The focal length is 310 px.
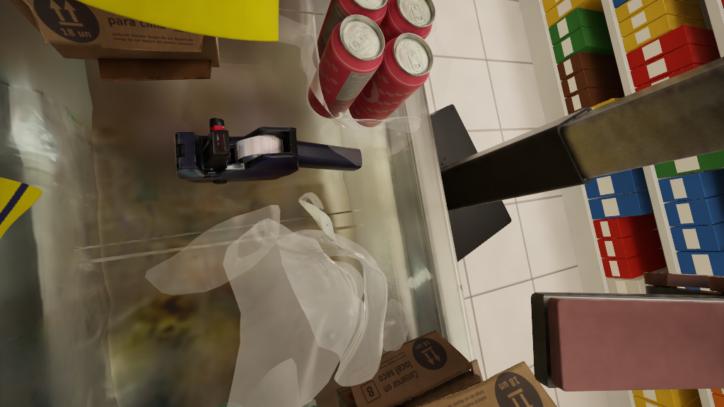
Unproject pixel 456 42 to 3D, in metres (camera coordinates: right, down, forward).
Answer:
(0.553, -0.947, 1.790)

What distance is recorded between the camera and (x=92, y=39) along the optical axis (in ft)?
1.019

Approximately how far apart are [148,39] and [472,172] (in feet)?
2.603

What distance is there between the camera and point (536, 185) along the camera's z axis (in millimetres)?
737

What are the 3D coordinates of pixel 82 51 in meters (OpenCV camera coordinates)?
(-0.330, -0.180, 0.361)

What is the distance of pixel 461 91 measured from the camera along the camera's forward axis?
1.750m

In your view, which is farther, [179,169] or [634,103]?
[634,103]

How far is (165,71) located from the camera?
1.289 feet

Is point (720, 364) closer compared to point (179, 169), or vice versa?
point (720, 364)

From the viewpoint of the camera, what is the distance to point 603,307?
0.231ft

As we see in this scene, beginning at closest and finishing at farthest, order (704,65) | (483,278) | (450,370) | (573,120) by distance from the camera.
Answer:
(450,370)
(704,65)
(573,120)
(483,278)

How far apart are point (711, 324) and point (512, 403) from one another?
27.1 centimetres

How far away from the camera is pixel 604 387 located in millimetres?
67

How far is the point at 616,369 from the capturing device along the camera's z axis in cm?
6.9

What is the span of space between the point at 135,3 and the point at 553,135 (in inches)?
28.13

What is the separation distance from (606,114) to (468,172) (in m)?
0.375

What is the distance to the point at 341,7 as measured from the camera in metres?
0.354

